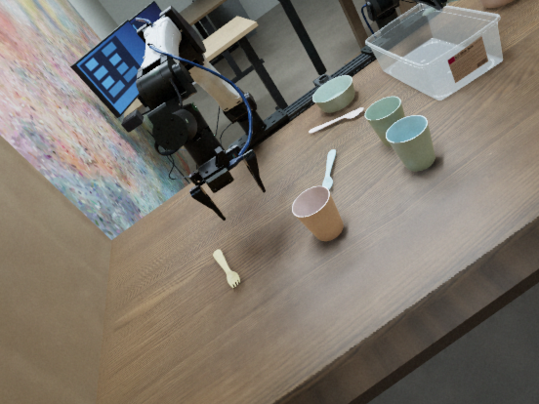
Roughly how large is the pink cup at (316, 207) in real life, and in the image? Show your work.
Physical span ≈ 10.2 cm
Edges: (302, 192), (339, 233)
Span in pixels = sqrt((339 - 302)^2 + (233 - 192)^2) = 55 px
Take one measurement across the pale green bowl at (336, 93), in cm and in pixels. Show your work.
Physical span ≈ 10.7 cm
Edges: (316, 104), (353, 85)
Span in pixels = sqrt((353 - 316)^2 + (104 - 85)^2) = 42 px
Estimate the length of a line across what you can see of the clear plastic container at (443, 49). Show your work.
Physical span ≈ 25.4 cm
Edges: (392, 76), (491, 12)
Span in pixels = sqrt((491 - 392)^2 + (76 - 12)^2) = 118 px
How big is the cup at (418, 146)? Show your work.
Physical span ≈ 10.1 cm
Edges: (400, 119), (430, 164)
Span in pixels = sqrt((430 - 400)^2 + (164 - 119)^2) = 54 px
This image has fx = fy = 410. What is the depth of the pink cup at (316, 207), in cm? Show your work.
Distance from the camera = focal length * physical span / span in pixels = 410 * 10.2 / 55 = 76.0 cm
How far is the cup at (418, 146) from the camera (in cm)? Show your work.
Distance from the camera = focal length * physical span / span in pixels = 410 * 10.1 / 54 = 76.7 cm
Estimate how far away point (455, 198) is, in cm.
67.4
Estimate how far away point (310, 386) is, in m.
0.569
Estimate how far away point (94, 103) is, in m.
2.112
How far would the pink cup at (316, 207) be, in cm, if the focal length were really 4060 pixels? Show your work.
Distance from the camera = focal length * physical span / span in pixels = 4060 * 10.2 / 55 = 752.9 cm
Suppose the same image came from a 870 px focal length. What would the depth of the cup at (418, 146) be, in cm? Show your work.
Distance from the camera = focal length * physical span / span in pixels = 870 * 10.1 / 54 = 162.7 cm
